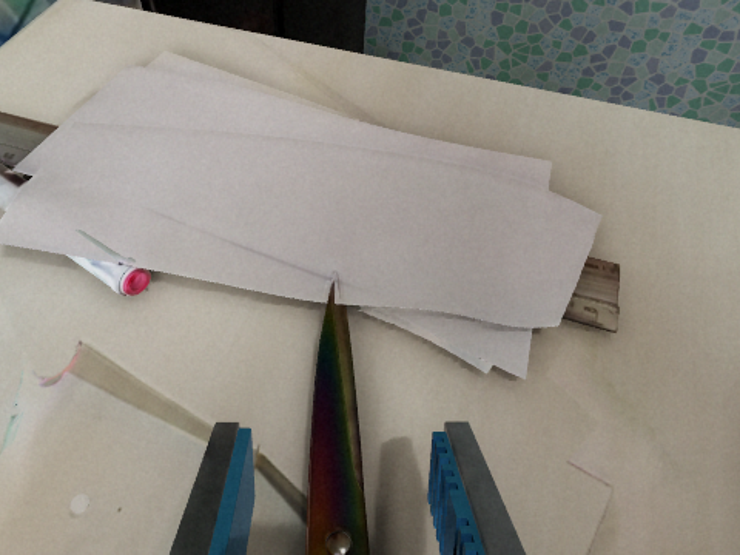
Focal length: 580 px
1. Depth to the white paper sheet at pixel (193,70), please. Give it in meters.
0.287
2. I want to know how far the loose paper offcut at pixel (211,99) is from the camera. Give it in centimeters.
27.2
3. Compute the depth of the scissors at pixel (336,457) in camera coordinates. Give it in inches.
6.7
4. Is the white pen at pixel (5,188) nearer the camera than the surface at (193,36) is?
Yes
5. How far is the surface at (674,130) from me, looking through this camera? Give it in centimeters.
28.6
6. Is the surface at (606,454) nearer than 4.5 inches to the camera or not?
No
